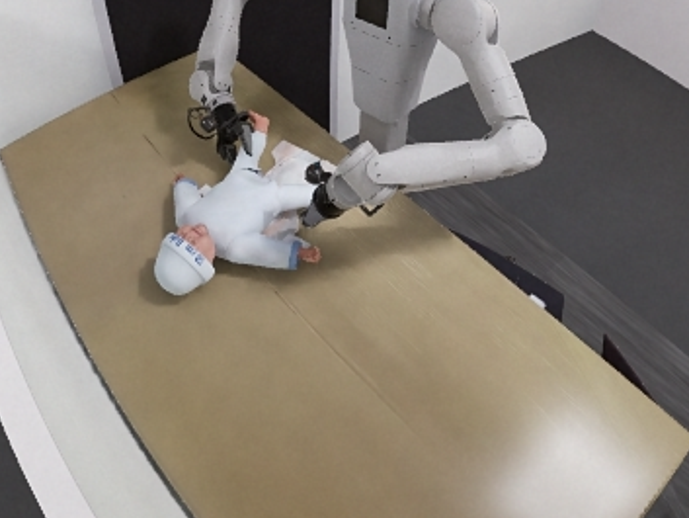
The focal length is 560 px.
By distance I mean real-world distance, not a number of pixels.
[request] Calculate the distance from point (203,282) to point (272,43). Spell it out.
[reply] one thousand one hundred eighty millimetres
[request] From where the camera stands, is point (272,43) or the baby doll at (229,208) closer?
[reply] the baby doll at (229,208)
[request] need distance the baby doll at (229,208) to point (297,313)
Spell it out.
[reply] two hundred seventy-one millimetres
